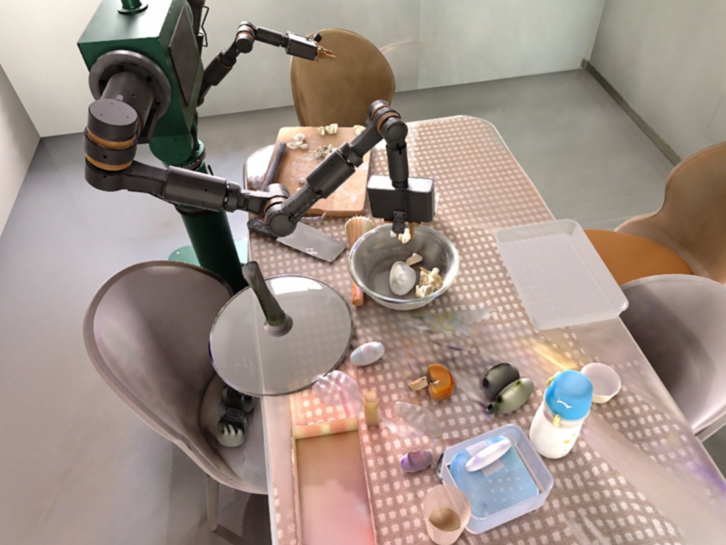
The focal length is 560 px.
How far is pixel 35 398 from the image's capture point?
2017 mm

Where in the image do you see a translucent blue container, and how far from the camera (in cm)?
[508, 481], 93.9 cm

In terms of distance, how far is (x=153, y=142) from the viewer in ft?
4.73

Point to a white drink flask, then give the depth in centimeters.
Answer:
(548,436), 97.7 centimeters

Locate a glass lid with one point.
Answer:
(261,325)

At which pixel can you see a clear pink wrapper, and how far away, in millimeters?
(340,382), 1142 millimeters

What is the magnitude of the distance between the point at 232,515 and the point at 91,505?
0.45 meters

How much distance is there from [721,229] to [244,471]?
4.971ft

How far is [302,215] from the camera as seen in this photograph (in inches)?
46.30

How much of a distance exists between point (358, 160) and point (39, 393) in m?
1.62

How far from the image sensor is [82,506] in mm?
1745

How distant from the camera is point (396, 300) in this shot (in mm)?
1194

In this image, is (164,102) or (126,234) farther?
(126,234)

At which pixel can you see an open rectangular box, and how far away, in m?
[337,524], 0.965 m

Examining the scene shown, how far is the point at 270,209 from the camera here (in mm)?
1176

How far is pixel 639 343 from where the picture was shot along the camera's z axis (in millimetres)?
1367

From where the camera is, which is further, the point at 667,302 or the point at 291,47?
the point at 291,47

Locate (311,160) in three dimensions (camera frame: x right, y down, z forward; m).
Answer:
(-0.152, -0.333, 1.650)

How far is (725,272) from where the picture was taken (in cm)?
161.3

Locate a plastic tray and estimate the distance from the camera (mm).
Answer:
(586, 292), 1288 mm

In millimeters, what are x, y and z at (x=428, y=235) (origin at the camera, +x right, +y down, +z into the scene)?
(159, -90, 1340)

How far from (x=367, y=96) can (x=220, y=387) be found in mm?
1290

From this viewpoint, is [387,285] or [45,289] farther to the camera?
[45,289]
